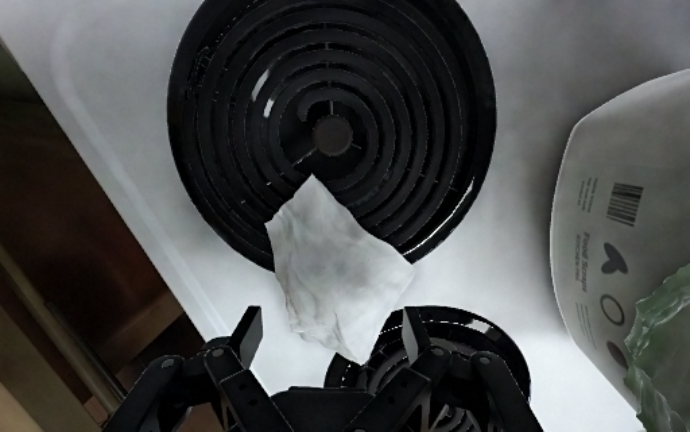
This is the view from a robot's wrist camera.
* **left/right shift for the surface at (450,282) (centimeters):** 10 right
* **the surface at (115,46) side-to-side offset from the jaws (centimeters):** 16 left
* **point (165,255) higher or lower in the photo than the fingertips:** higher
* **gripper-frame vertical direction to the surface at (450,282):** down
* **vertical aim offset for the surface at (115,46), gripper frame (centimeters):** 17 up
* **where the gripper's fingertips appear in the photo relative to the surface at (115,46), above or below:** below
